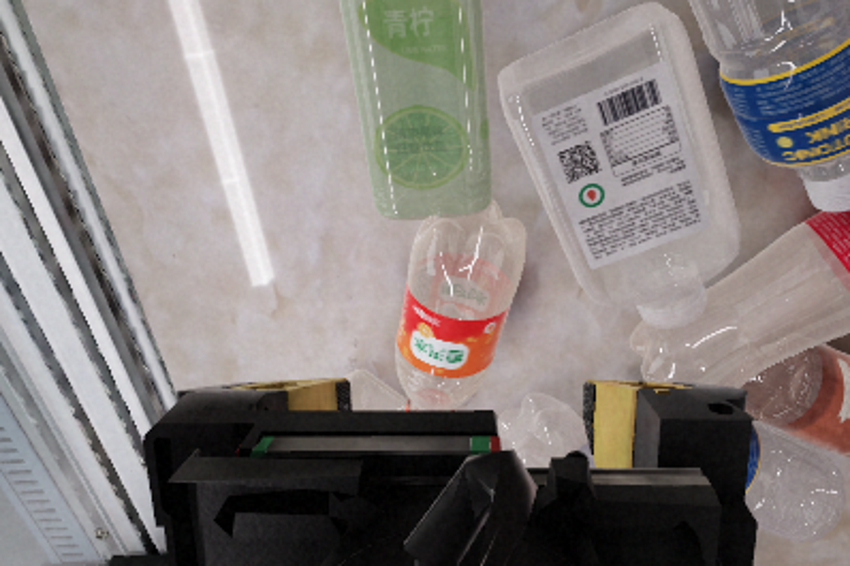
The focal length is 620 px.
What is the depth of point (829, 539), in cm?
49.9
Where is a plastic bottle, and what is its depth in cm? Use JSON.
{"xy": [441, 304], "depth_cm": 30.6}
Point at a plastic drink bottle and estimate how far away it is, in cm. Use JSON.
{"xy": [821, 48], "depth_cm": 24.1}
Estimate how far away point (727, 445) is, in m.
0.134
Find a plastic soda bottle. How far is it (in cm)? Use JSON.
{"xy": [780, 319], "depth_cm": 31.5}
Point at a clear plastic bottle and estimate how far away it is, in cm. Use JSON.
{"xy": [639, 107], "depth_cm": 26.1}
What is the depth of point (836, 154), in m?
0.264
